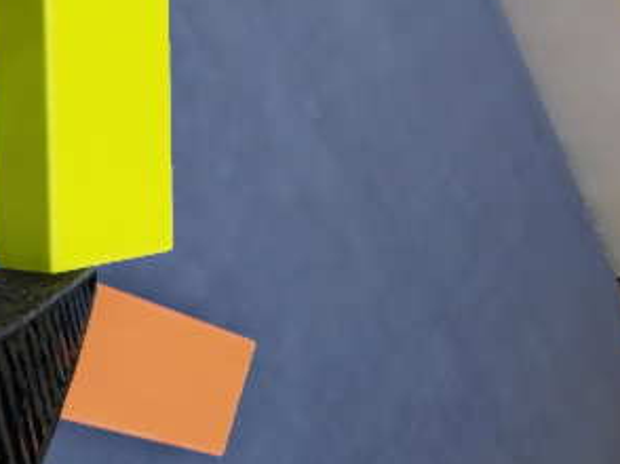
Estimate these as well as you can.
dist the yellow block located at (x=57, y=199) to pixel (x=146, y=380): 0.079 metres
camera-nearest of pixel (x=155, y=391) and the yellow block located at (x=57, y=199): the yellow block located at (x=57, y=199)
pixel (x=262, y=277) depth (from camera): 0.298 metres
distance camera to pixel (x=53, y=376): 0.173 metres
